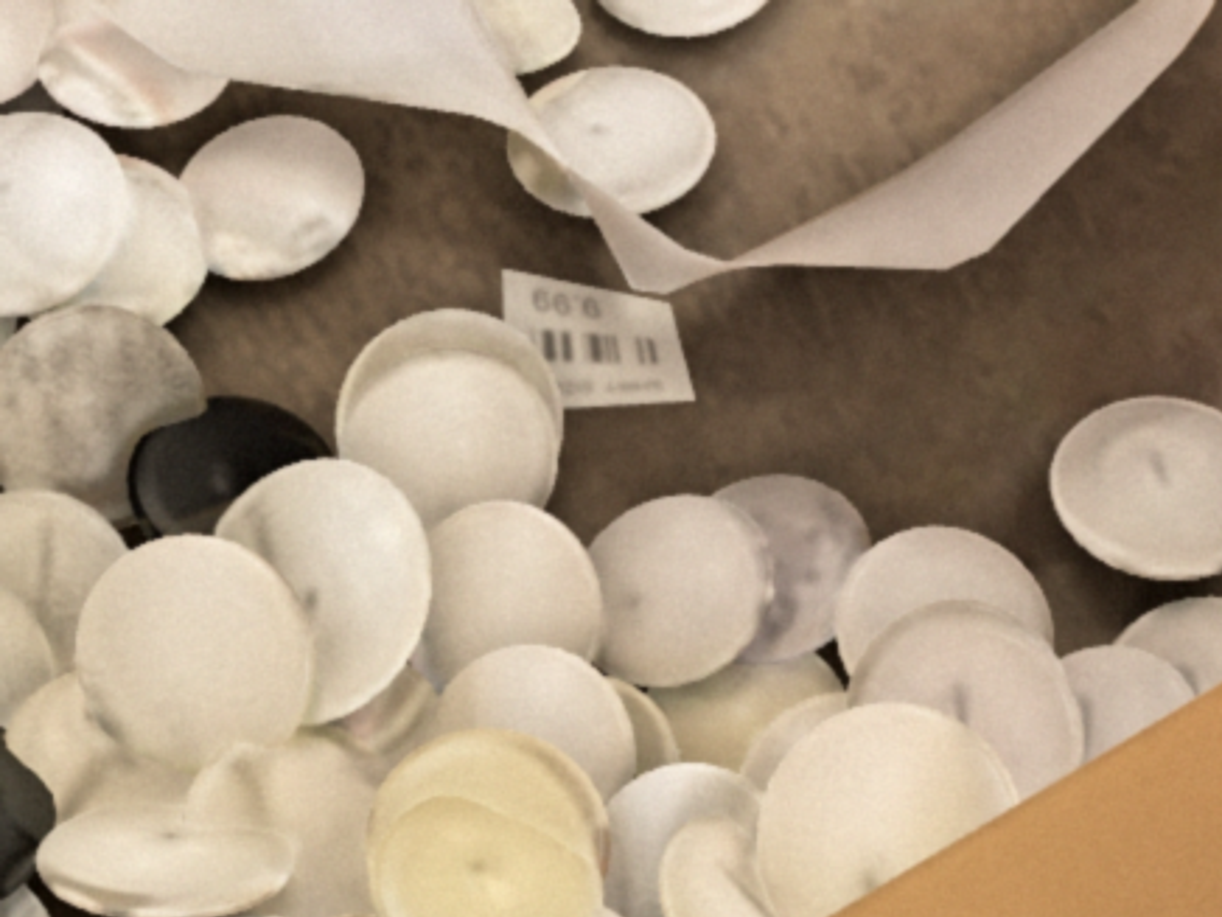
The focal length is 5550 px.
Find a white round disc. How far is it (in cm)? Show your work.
Position in the image: (245, 217)
Edges: (193, 220), (361, 170)
Size in the image = √((361 - 193)² + (220 - 170)²) = 175 px
Real size ≈ 3.4 cm
Distance from the camera = focal length × real size / size in the image = 5550 × 3.4 / 175 = 107.8 cm
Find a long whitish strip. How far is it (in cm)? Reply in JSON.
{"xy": [231, 43], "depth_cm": 106.0}
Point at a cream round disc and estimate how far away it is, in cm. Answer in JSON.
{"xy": [522, 895], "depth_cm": 99.3}
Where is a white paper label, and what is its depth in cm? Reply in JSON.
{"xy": [623, 368], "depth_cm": 107.4}
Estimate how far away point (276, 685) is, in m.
1.026
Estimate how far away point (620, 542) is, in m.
1.048
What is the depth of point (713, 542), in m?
1.042
